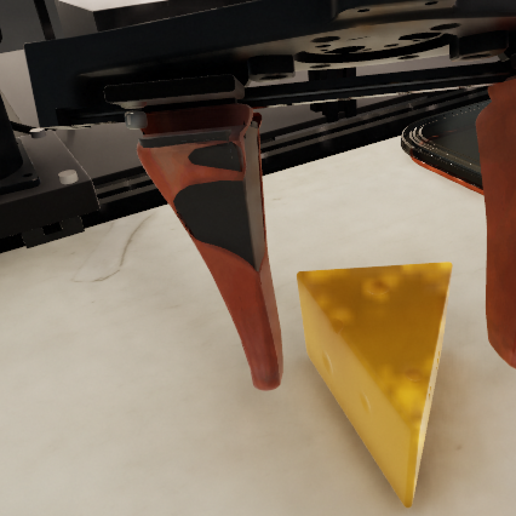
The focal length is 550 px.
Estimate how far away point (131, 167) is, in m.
0.411
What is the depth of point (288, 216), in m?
0.290
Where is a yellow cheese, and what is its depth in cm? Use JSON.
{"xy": [363, 366], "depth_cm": 14.2}
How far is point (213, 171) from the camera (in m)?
0.120
